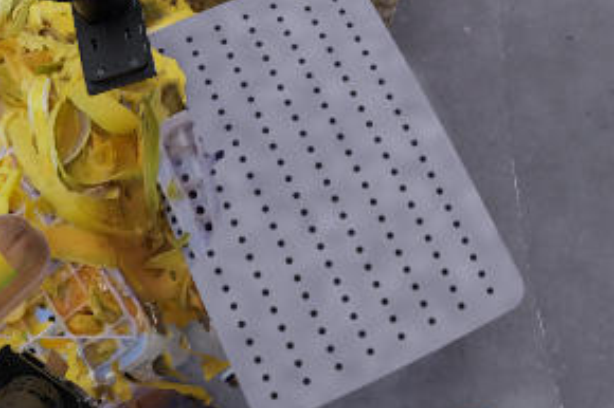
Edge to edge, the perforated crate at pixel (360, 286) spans 336 mm.
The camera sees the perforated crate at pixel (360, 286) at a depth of 689 mm.
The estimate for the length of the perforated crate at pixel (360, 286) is 485 mm.
